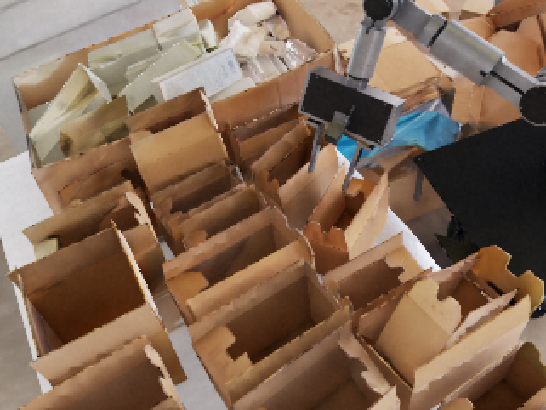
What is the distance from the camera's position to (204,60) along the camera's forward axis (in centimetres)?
130.5

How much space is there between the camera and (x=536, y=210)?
165.1 cm

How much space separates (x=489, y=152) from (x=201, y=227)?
37.25 inches

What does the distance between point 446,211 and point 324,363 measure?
1.189 m

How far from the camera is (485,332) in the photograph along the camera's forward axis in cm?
96.3

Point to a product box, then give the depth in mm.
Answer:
(91, 130), 1250 mm

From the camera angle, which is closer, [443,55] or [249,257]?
[443,55]

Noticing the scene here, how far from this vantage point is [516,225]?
1.630m

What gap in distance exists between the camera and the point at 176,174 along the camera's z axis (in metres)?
1.258

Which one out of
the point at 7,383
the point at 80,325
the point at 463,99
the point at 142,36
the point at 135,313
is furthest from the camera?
the point at 463,99

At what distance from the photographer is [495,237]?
1615 millimetres

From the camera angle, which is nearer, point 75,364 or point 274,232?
point 75,364

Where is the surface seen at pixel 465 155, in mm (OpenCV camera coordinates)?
(534, -140, 1780)

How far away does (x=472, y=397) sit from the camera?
107.4cm

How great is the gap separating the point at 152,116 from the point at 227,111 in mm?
176

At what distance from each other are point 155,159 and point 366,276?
456 mm

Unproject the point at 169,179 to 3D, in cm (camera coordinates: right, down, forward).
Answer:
(-21.3, -5.3, 126.1)

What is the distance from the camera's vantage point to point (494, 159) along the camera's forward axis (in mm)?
1763
